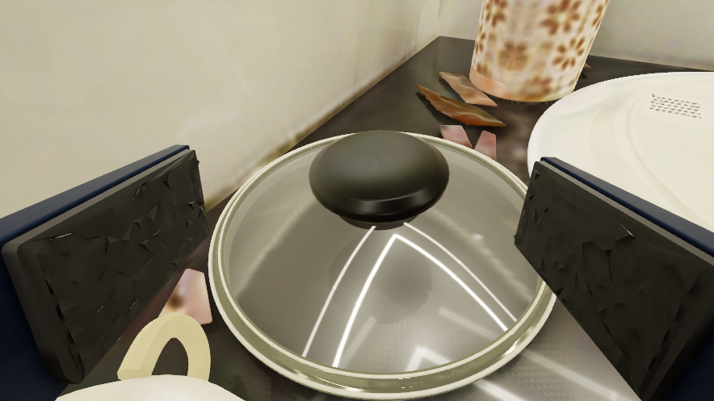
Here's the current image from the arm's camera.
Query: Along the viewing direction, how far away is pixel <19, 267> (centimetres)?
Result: 4.3 centimetres
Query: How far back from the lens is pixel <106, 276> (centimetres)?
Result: 5.7 centimetres
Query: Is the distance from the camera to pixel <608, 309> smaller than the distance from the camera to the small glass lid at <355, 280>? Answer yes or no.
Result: yes
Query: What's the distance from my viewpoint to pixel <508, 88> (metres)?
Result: 0.253 metres
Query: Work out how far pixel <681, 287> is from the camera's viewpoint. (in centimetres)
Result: 4.7 centimetres
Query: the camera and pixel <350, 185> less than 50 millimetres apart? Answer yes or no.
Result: no
